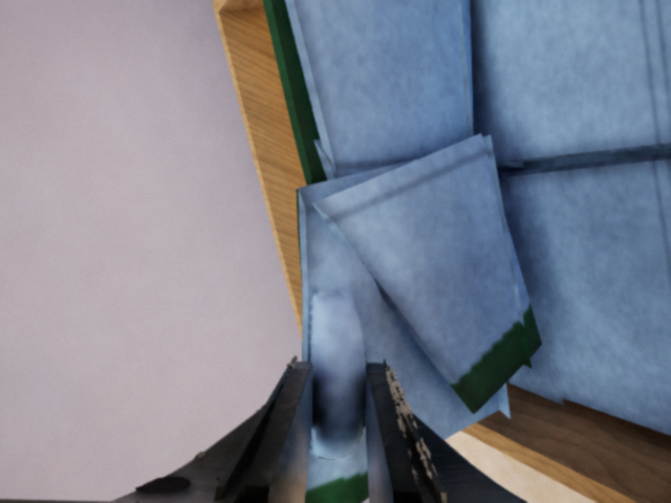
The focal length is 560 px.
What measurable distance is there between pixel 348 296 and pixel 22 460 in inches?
13.32

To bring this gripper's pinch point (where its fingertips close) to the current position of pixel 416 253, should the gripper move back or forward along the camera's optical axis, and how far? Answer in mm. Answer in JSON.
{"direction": "forward", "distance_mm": 21}

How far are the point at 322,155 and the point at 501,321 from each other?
78 mm

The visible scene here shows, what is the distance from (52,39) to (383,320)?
409 millimetres

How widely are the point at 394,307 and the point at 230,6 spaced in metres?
0.24

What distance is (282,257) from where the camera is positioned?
0.36 m

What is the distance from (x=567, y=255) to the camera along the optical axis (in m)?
0.18

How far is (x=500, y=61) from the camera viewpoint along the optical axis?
18.6 centimetres

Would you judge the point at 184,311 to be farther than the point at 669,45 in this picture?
Yes

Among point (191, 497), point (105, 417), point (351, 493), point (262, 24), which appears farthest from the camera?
point (105, 417)

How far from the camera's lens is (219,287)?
44.8 centimetres

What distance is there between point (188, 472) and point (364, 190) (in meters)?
0.09

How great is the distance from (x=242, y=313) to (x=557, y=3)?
13.51 inches

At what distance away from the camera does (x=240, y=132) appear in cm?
48.2

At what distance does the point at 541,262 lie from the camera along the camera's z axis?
196mm

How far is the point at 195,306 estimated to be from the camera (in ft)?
1.44

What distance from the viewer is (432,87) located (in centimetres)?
17.5

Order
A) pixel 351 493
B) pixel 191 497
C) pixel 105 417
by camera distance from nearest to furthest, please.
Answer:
1. pixel 191 497
2. pixel 351 493
3. pixel 105 417

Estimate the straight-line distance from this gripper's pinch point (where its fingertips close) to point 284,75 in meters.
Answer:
0.07

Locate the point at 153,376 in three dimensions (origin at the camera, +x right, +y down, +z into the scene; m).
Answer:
(-0.135, 0.093, 0.416)

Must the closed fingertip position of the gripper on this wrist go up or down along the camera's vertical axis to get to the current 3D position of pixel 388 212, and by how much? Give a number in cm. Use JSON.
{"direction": "up", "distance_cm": 3.6}

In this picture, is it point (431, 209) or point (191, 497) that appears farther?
point (431, 209)

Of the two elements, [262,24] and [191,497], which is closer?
[191,497]

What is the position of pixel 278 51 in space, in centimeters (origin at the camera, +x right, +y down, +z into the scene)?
(-1.5, -5.3, 14.9)

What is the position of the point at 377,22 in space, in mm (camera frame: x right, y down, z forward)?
(12, -66, 160)

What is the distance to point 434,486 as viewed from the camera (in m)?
0.07

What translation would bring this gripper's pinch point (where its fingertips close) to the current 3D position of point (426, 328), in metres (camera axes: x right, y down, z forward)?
(0.026, -0.002, 0.023)
